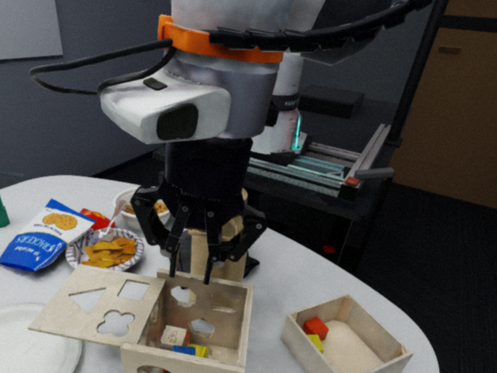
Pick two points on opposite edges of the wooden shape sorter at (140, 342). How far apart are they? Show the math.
True size ≈ 25.8 cm
Endpoints: (30, 323), (245, 361)
Size in pixels = √((245 − 30)² + (361 − 323)²) = 218 px
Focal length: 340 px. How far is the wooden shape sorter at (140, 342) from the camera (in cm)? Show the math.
Depth = focal length × true size / size in pixels = 340 × 25.8 / 218 = 40.2 cm
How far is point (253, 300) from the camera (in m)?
0.635
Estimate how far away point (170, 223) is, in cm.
83.7
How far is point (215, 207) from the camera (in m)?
0.321
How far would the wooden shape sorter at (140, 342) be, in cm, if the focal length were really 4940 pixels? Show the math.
Depth = focal length × true size / size in pixels = 4940 × 25.8 / 218 = 584.6 cm
